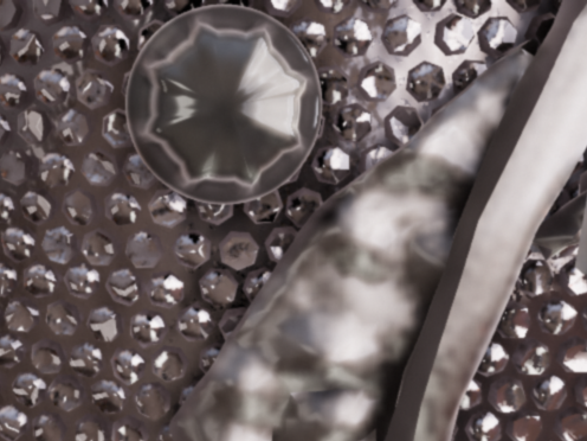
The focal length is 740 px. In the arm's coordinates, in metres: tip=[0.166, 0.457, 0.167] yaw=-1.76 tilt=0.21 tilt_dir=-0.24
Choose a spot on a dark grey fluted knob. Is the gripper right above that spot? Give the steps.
Dark grey fluted knob: at (210, 101)
Where the gripper would land: (217, 163)
Error right in the image ≈ -0.001 m
Error up in the image ≈ 0.013 m
Image right, in the arm's axes = (cos(yaw), sin(yaw)) = (cos(-1.76), sin(-1.76)) = (-0.188, -0.982)
Image up, in the arm's axes = (-sin(yaw), cos(yaw)) = (0.982, -0.188)
Move = error right · image right + error up · image up = -0.001 · (-0.188, -0.982) + 0.013 · (0.982, -0.188) = (0.013, -0.001) m
Goal = tip + move = (0.166, 0.457) + (0.013, -0.001) = (0.179, 0.456) m
Length of the move = √(0.013² + (-0.001)²) = 0.013 m
Lined up (within 0.02 m)? 0.013 < 0.02, so yes
